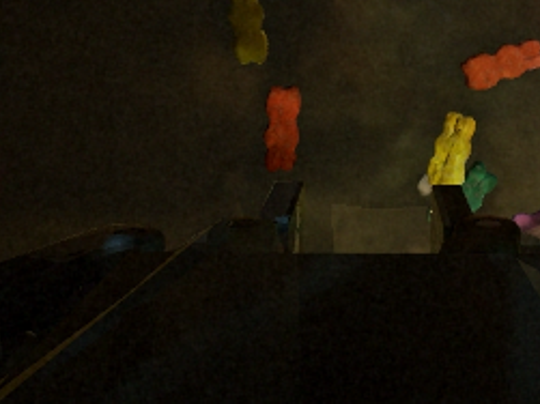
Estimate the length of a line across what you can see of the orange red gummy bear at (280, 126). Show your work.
Actual size ≈ 2.9 cm
Edge pixels: (278, 169), (283, 88)
Size in pixels = √((283 − 278)² + (169 − 88)²) = 81 px
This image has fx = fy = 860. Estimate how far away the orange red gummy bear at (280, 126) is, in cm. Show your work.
Depth = focal length × actual size ÷ size in pixels = 860 × 2.9 ÷ 81 = 30.8 cm
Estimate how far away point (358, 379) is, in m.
0.044
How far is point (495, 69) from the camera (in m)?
0.305
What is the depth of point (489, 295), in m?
0.058
